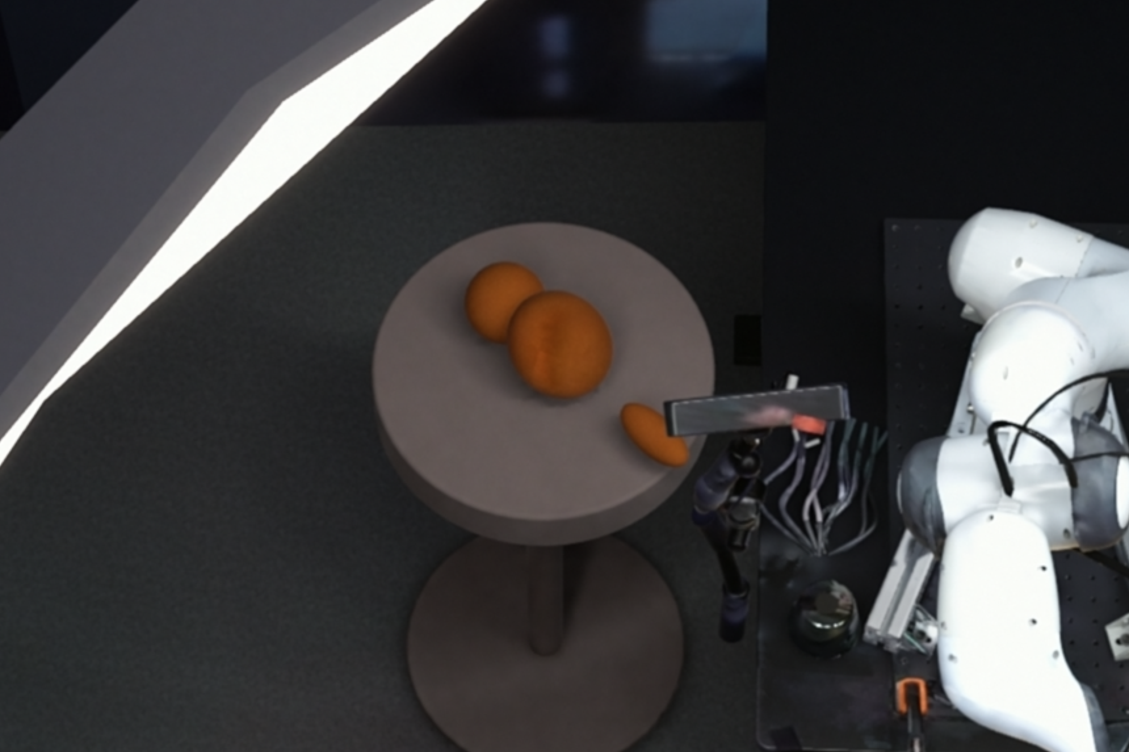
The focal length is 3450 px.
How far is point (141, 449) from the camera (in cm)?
458.1
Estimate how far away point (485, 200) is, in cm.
477.9
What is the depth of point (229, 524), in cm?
453.2
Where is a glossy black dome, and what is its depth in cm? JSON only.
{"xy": [819, 620], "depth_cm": 361.1}
